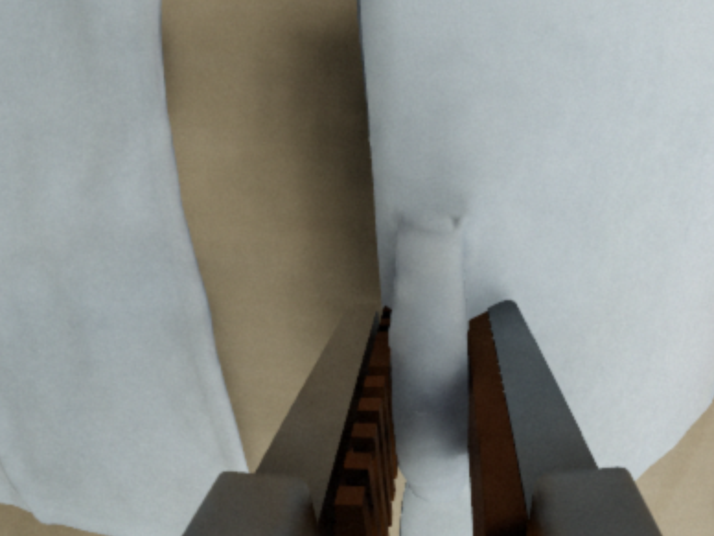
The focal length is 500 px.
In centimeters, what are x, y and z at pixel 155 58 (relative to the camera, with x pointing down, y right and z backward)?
(-6.1, -6.0, -13.0)

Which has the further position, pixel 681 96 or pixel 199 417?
pixel 199 417

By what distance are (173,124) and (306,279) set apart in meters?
0.063

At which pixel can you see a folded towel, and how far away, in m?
(595,105), 0.062 m

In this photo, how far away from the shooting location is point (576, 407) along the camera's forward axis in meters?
0.087

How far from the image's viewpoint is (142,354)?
16.8cm

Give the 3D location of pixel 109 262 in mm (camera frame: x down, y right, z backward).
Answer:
(-3, -84, -155)

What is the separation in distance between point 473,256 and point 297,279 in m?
0.098

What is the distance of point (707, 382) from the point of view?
127 millimetres

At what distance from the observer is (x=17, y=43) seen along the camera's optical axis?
0.448 feet

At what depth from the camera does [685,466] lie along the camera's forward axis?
0.505 feet

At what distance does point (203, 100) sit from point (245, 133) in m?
0.017

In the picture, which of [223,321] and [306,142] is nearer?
[306,142]

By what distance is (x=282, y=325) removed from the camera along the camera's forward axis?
0.516 feet

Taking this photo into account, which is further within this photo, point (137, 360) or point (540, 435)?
point (137, 360)

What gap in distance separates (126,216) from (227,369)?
6.2 cm

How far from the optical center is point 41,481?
20.4cm

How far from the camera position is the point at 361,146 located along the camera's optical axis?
0.135m
